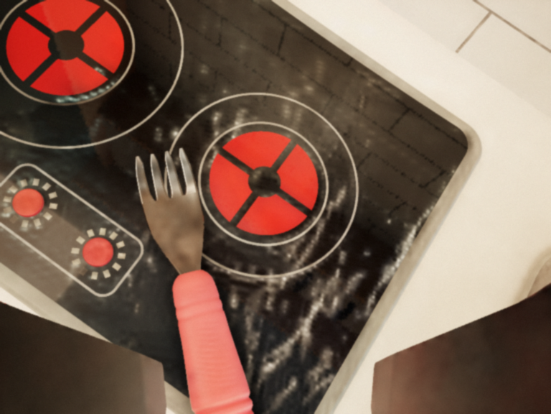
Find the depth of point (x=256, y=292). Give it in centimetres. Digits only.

24

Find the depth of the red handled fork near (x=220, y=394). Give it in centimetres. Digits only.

21

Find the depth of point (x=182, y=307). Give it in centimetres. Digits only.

22

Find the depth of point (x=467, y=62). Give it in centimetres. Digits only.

30

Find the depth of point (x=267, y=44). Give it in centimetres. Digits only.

28

